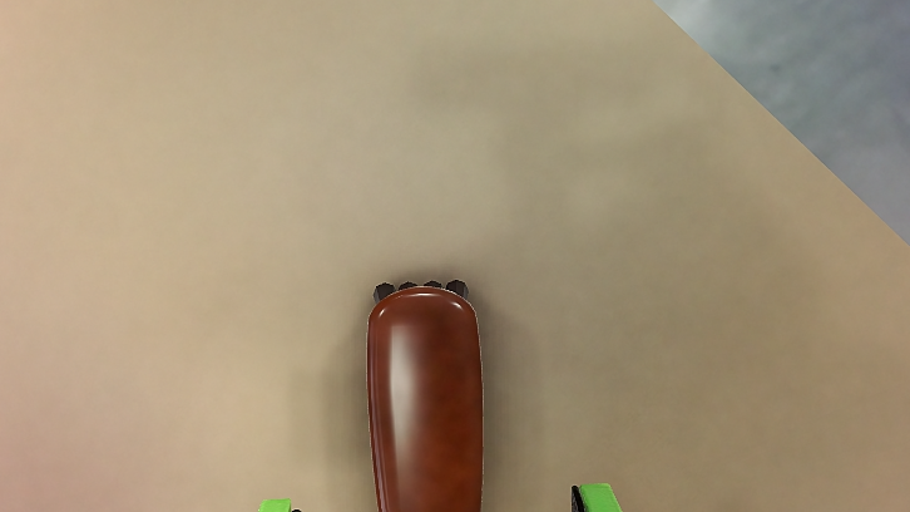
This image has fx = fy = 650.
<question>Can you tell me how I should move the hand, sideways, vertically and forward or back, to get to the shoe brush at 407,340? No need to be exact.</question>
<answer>left by 1 cm / up by 3 cm / forward by 4 cm</answer>
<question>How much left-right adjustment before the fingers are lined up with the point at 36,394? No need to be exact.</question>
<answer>left by 13 cm</answer>
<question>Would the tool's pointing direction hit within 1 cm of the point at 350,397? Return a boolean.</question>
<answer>false</answer>
